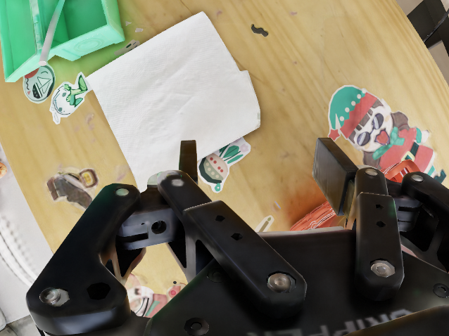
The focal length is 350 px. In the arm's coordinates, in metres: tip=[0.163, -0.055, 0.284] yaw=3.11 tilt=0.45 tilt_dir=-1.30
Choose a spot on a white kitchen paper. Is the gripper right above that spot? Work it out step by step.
White kitchen paper: pixel (160, 93)
Where the gripper would land: (248, 151)
Error right in the picture ≈ -0.092 m
Error up in the picture ≈ 0.063 m
Picture right, in the arm's axes = (cos(yaw), sin(yaw)) = (cos(3.11), sin(3.11)) = (-1.000, 0.032)
Picture up, in the arm's axes = (-sin(yaw), cos(yaw)) = (-0.032, -1.000)
Move = error right × picture right + error up × picture up = -0.092 × (-1.000, 0.032) + 0.063 × (-0.032, -1.000) = (0.090, -0.066) m
Target = tip + move = (0.163, -0.055) + (0.090, -0.066) = (0.253, -0.121) m
Distance to move = √(0.090² + (-0.066)²) = 0.112 m
Lined up (within 0.02 m)? 0.112 ≥ 0.02, so no
